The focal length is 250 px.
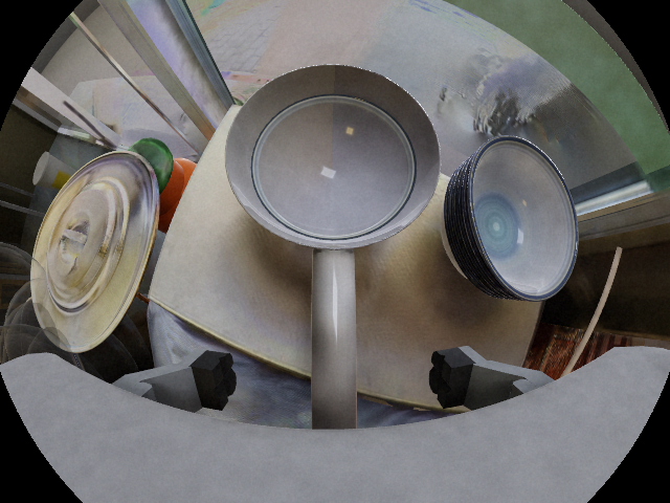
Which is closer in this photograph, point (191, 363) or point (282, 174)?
point (191, 363)

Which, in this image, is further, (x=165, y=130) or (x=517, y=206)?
(x=165, y=130)

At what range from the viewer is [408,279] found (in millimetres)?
324

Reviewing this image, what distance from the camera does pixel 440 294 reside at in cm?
32.3

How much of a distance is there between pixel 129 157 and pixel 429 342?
771mm

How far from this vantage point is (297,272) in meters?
0.321

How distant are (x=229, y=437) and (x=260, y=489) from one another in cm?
1.2

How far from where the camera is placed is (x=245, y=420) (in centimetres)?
31.5

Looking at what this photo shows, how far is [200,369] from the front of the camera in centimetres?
6.6

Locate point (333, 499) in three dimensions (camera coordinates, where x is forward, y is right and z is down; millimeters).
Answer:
(20, 0, 31)

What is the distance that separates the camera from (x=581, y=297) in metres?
0.290

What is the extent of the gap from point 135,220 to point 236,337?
352 millimetres

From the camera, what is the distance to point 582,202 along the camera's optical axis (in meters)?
0.261

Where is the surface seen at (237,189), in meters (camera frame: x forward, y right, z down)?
(0.203, -0.088, -0.056)

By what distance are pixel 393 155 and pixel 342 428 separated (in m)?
0.278

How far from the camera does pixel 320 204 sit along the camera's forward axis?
0.920 feet

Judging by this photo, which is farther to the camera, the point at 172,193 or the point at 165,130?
the point at 165,130
